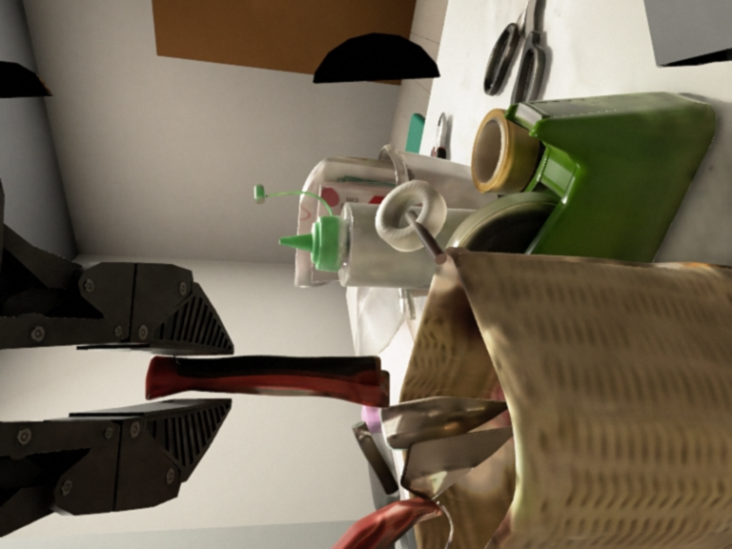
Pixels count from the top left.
line length the black handled scissors near x=526, y=15 to pixel x=619, y=117 (cm): 25.9
the black handled scissors near x=526, y=15 z distance from camera (cm): 43.7
pixel x=37, y=488 to the green tape dispenser near x=613, y=200 straight line (cm): 28.7
nearest to cam (the green tape dispenser near x=613, y=200|pixel x=37, y=488): pixel x=37, y=488
more distant: pixel x=485, y=431 or pixel x=599, y=401: pixel x=485, y=431
lens-to-pixel x=619, y=117 distance (cm): 24.0
pixel x=599, y=294 distance to camera (cm): 18.8
